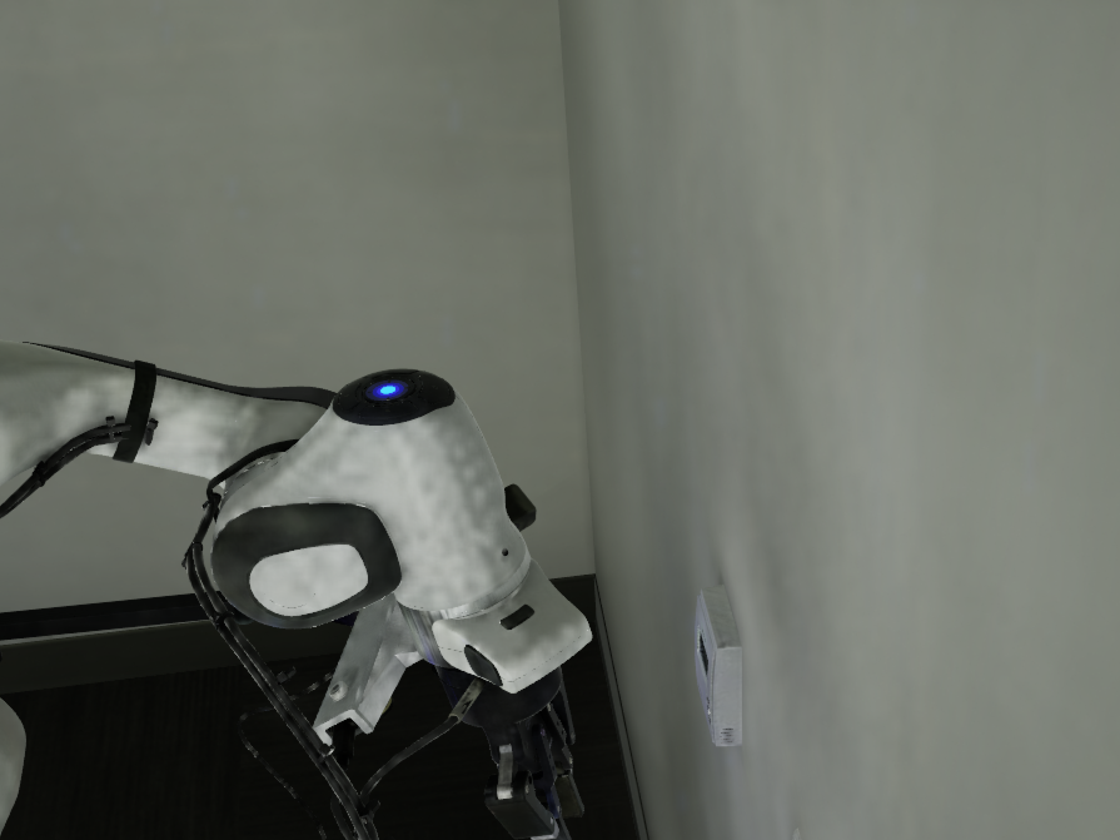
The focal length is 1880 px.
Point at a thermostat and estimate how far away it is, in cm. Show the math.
Location: (711, 655)
Endpoints: (718, 585), (718, 745)
Span in pixels = 745 - 585 = 160 px
Real span ≈ 13.8 cm
Distance = focal length · real span / span in pixels = 1880 · 13.8 / 160 = 162.2 cm
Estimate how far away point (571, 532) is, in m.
3.169
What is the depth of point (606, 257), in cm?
234.0
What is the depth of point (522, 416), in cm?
301.5
